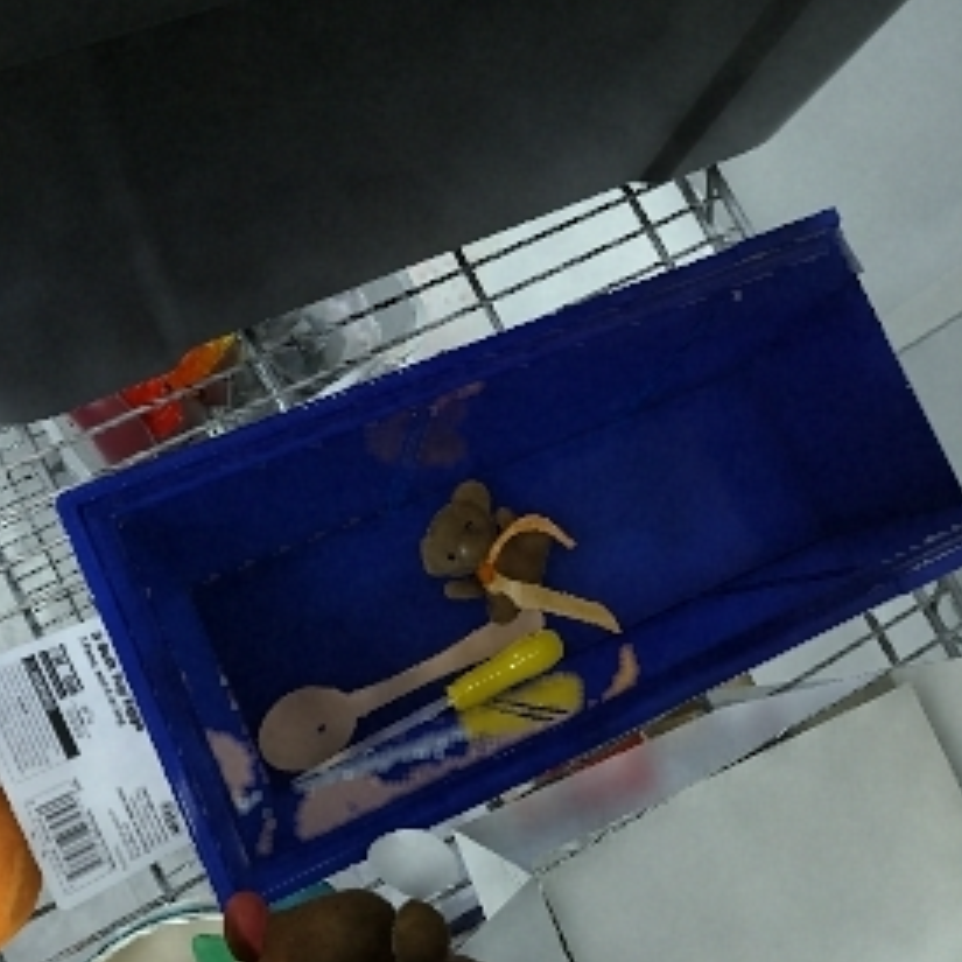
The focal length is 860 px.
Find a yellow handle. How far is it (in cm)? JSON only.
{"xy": [543, 645], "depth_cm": 37.0}
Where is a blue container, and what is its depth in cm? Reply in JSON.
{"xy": [676, 498], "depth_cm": 41.8}
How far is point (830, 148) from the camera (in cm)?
108.1
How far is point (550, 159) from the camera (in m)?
0.37
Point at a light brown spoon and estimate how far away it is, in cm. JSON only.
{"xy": [288, 746], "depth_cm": 36.7}
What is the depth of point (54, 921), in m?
1.02
